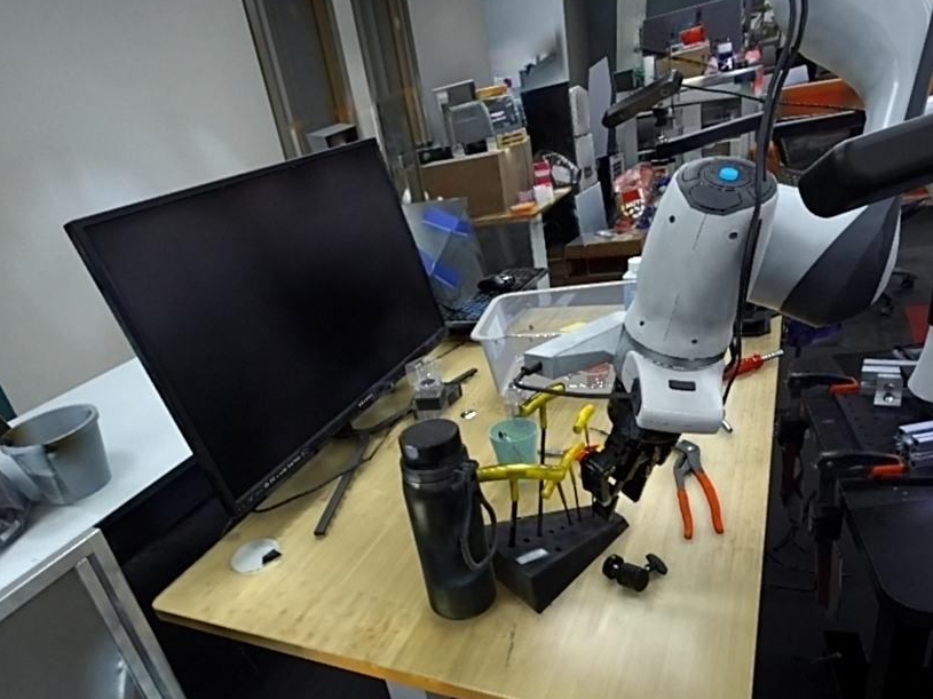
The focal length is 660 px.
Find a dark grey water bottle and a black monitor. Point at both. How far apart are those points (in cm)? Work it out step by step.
Dark grey water bottle: pixel (445, 500), depth ~ 68.9 cm
Black monitor: pixel (259, 340), depth ~ 99.9 cm
Offset in the image plane ~ 35.4 cm
Depth offset = 99.9 - 68.9 = 31.0 cm
Total distance = sqrt(offset in the image plane**2 + depth offset**2) = sqrt(35.4**2 + 31.0**2) = 47.1 cm
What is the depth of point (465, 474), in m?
0.674
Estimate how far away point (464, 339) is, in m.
1.605
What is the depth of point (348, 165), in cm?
123.2
